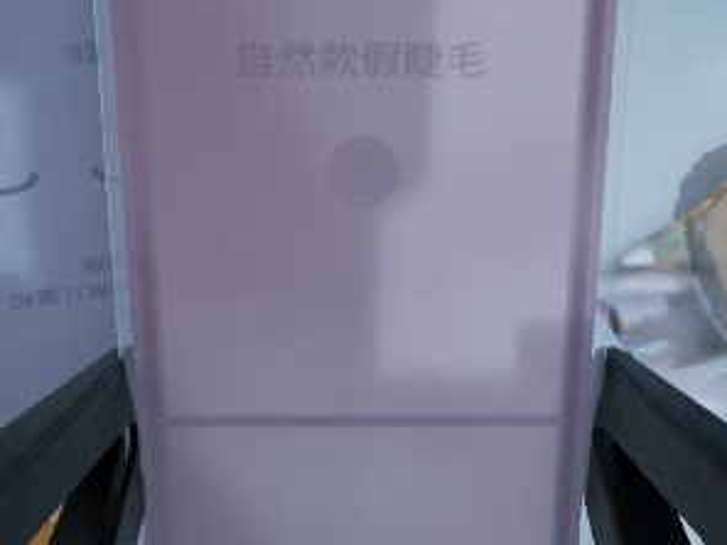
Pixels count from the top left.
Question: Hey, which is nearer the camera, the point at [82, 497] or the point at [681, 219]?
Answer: The nearer one is the point at [82, 497].

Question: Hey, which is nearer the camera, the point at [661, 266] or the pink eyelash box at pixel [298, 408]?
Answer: The nearer one is the pink eyelash box at pixel [298, 408].

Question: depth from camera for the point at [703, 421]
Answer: That's 7.1cm.

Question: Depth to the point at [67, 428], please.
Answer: The point at [67, 428] sits about 6.8cm away.

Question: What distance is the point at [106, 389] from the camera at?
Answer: Looks like 7.9cm.

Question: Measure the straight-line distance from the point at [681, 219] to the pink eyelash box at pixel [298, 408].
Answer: 14.7cm or so.

